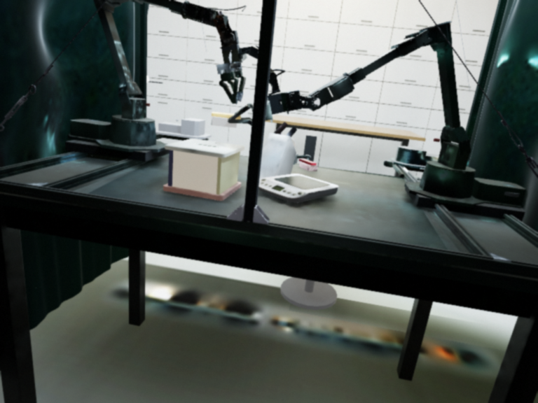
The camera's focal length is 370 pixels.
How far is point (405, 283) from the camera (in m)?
0.699
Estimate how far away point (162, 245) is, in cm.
76.1
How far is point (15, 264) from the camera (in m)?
0.852
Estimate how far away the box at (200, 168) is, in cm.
92.2
